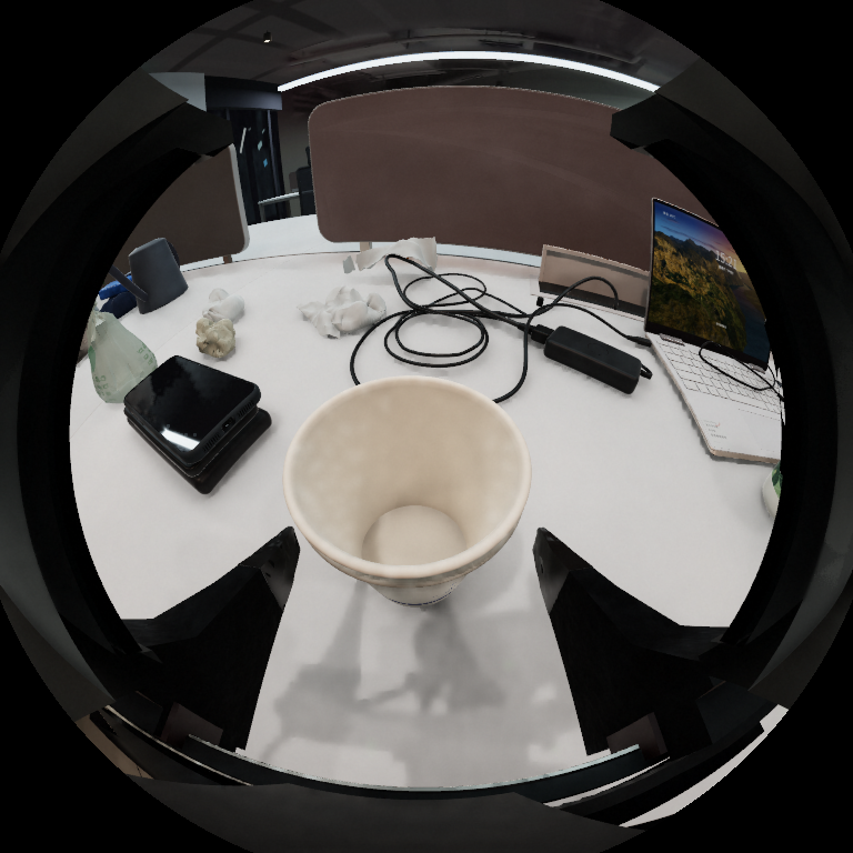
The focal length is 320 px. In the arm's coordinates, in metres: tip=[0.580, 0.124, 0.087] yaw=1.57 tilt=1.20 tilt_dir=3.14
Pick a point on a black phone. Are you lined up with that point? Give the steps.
Black phone: pixel (183, 419)
Where the gripper would land if lowered straight down: (418, 583)
Error right in the image ≈ -0.176 m
Error up in the image ≈ 0.093 m
Image right, in the arm's axes = (cos(yaw), sin(yaw)) = (cos(1.57), sin(1.57)) = (0.001, 1.000)
Image up, in the arm's axes = (-sin(yaw), cos(yaw)) = (-1.000, 0.001)
Move = error right · image right + error up · image up = -0.176 · (0.001, 1.000) + 0.093 · (-1.000, 0.001) = (-0.093, -0.176) m
New position = tip + move = (0.580, 0.124) + (-0.093, -0.176) = (0.487, -0.052) m
Distance to move = √((-0.093)² + (-0.176)²) = 0.199 m
Lined up (within 0.02 m)? 0.199 ≥ 0.02, so no
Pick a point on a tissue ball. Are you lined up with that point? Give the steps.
Tissue ball: pixel (340, 315)
Where the gripper would land if lowered straight down: (418, 583)
Error right in the image ≈ -0.089 m
Error up in the image ≈ 0.272 m
Image right, in the arm's axes = (cos(yaw), sin(yaw)) = (cos(1.57), sin(1.57)) = (0.001, 1.000)
Image up, in the arm's axes = (-sin(yaw), cos(yaw)) = (-1.000, 0.001)
Move = error right · image right + error up · image up = -0.089 · (0.001, 1.000) + 0.272 · (-1.000, 0.001) = (-0.272, -0.089) m
New position = tip + move = (0.580, 0.124) + (-0.272, -0.089) = (0.308, 0.035) m
Distance to move = √((-0.272)² + (-0.089)²) = 0.286 m
Lined up (within 0.02 m)? 0.286 ≥ 0.02, so no
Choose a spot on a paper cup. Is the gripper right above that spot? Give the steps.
Paper cup: pixel (445, 457)
Where the gripper would land if lowered straight down: (418, 583)
Error right in the image ≈ 0.013 m
Error up in the image ≈ 0.046 m
Image right, in the arm's axes = (cos(yaw), sin(yaw)) = (cos(1.57), sin(1.57)) = (0.001, 1.000)
Image up, in the arm's axes = (-sin(yaw), cos(yaw)) = (-1.000, 0.001)
Move = error right · image right + error up · image up = 0.013 · (0.001, 1.000) + 0.046 · (-1.000, 0.001) = (-0.046, 0.013) m
New position = tip + move = (0.580, 0.124) + (-0.046, 0.013) = (0.534, 0.137) m
Distance to move = √((-0.046)² + 0.013²) = 0.048 m
Lined up (within 0.02 m)? 0.048 ≥ 0.02, so no
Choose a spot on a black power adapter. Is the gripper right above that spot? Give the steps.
Black power adapter: pixel (619, 362)
Where the gripper would land if lowered straight down: (418, 583)
Error right in the image ≈ 0.192 m
Error up in the image ≈ 0.185 m
Image right, in the arm's axes = (cos(yaw), sin(yaw)) = (cos(1.57), sin(1.57)) = (0.001, 1.000)
Image up, in the arm's axes = (-sin(yaw), cos(yaw)) = (-1.000, 0.001)
Move = error right · image right + error up · image up = 0.192 · (0.001, 1.000) + 0.185 · (-1.000, 0.001) = (-0.185, 0.192) m
New position = tip + move = (0.580, 0.124) + (-0.185, 0.192) = (0.395, 0.316) m
Distance to move = √((-0.185)² + 0.192²) = 0.267 m
Lined up (within 0.02 m)? 0.267 ≥ 0.02, so no
